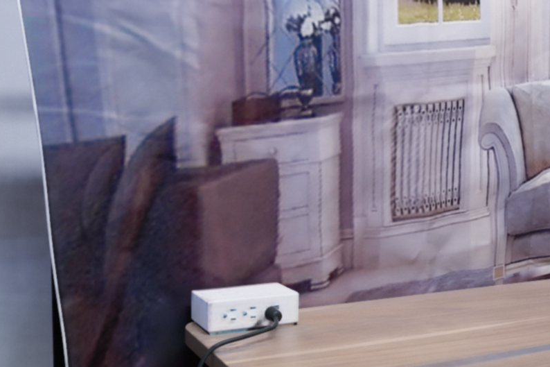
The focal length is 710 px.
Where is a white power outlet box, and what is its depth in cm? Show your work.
Location: (213, 302)
Edges: (191, 313), (298, 303)
Apparent span = √((298 - 191)² + (313 - 303)²) = 107 px
True span ≈ 15.5 cm
Distance = focal length · true span / apparent span = 710 · 15.5 / 107 = 102.9 cm
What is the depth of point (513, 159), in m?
1.23
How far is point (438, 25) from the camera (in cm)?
111.6
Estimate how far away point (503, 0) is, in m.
1.18
